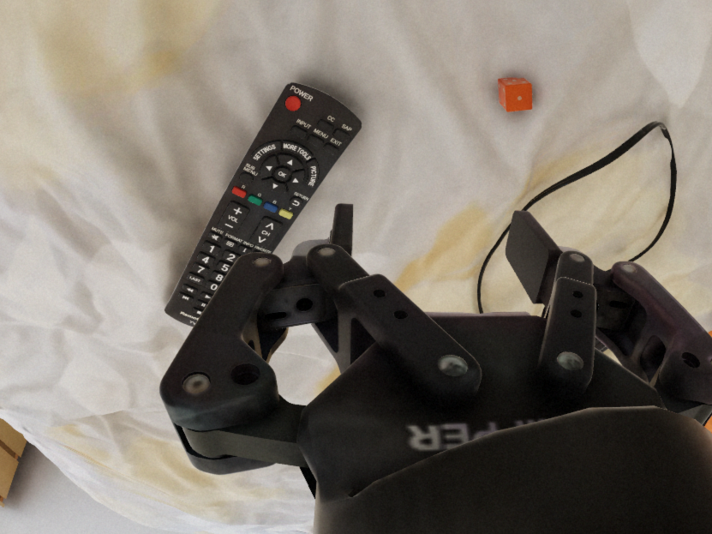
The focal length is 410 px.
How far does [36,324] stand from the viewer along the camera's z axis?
1.135ft

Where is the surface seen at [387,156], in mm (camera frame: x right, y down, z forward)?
(20, -68, 250)

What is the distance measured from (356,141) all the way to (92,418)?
50.0 centimetres

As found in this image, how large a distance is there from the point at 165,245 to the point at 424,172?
0.181 m

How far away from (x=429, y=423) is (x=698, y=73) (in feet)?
0.970

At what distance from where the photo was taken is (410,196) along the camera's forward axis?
273 millimetres

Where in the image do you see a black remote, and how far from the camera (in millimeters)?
(251, 203), 235 millimeters

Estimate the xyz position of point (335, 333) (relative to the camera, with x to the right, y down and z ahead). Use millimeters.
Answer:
(-6, 20, 124)

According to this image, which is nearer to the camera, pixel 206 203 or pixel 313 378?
pixel 206 203

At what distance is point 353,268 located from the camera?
4.41 inches

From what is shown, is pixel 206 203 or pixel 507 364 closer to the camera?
pixel 507 364

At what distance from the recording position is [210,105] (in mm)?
220

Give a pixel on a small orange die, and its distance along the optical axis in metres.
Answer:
(520, 99), 0.204 metres

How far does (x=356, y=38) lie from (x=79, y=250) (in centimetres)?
25.8

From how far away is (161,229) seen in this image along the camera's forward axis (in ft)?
0.824

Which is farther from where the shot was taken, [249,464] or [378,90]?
[378,90]

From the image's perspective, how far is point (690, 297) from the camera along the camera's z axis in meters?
0.342

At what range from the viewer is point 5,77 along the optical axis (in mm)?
174

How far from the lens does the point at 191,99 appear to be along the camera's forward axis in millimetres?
211

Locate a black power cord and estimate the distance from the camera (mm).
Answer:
[583, 172], 220 mm
